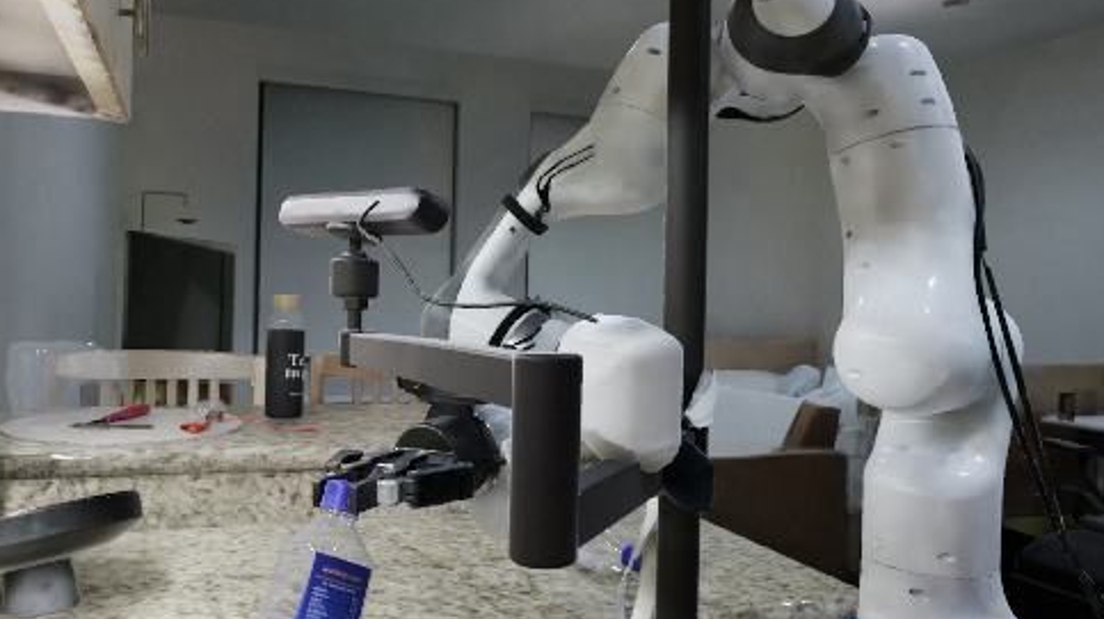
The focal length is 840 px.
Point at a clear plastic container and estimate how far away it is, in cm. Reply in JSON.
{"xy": [69, 387], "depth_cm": 143.2}
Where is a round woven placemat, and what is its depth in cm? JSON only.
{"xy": [113, 437], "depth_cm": 127.5}
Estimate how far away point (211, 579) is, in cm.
101.6
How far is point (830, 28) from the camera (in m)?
0.72
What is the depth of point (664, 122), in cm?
79.4
